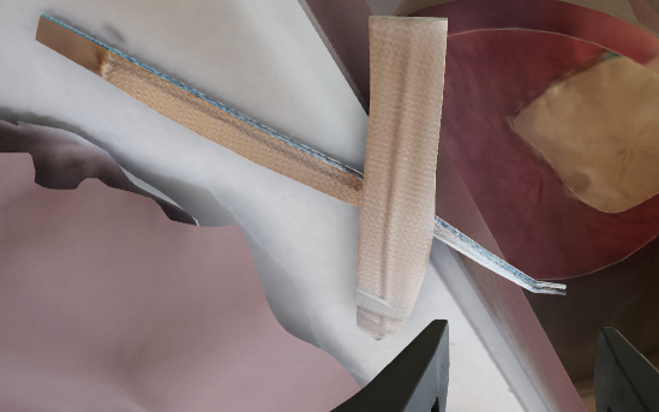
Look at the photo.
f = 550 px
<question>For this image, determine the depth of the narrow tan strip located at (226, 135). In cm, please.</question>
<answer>Around 16.9 centimeters</answer>
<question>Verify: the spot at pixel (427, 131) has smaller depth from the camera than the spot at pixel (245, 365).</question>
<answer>Yes</answer>
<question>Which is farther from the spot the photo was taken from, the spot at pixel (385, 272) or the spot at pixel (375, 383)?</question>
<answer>The spot at pixel (385, 272)</answer>
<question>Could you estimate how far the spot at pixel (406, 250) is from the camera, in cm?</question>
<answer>Around 17.2 centimeters</answer>
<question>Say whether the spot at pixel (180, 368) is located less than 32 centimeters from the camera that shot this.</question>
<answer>Yes</answer>
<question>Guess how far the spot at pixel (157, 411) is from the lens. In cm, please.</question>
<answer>Around 18.6 centimeters</answer>
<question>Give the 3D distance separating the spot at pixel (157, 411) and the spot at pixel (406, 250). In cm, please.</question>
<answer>Around 8.4 centimeters</answer>
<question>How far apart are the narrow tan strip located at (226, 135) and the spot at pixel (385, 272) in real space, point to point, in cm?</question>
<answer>Around 6.2 centimeters</answer>
